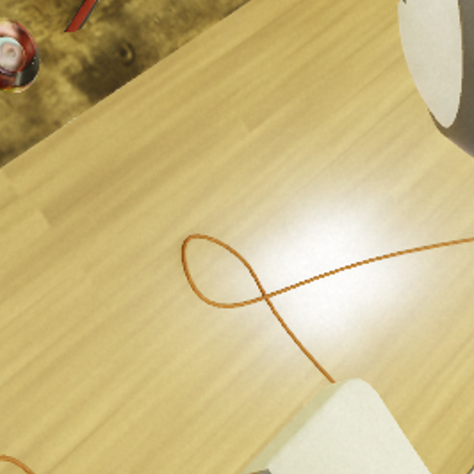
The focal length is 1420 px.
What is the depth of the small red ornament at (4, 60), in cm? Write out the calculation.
Actual size ≈ 4.5 cm
Edges: (4, 18), (4, 92)
Size in the image = 92 − 18 = 74 px
Distance = focal length × actual size ÷ size in the image = 1420 × 4.5 ÷ 74 = 86.4 cm
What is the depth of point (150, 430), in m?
1.787
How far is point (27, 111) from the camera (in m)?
0.860
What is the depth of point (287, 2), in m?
2.211
